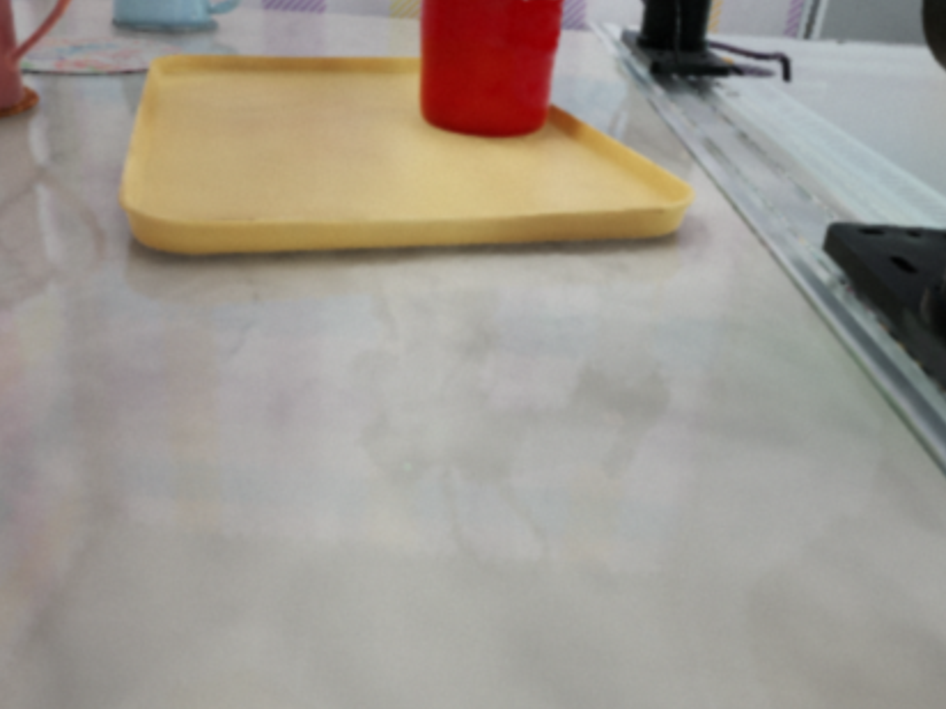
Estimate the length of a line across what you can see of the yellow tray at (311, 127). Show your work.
True size ≈ 27.6 cm
Edges: (126, 154), (640, 154)
Size in the image = 640 - 126 = 514 px
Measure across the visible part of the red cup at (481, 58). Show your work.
True size ≈ 8.3 cm
Edges: (420, 57), (555, 60)
Size in the image = √((555 - 420)² + (60 - 57)²) = 135 px
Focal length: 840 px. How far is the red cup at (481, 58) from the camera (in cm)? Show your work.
Depth = focal length · true size / size in the image = 840 · 8.3 / 135 = 51.6 cm
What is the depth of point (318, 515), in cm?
20.7
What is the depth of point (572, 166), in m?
0.475
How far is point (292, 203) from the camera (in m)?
0.393
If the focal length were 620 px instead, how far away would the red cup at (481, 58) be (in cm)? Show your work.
Depth = focal length · true size / size in the image = 620 · 8.3 / 135 = 38.1 cm
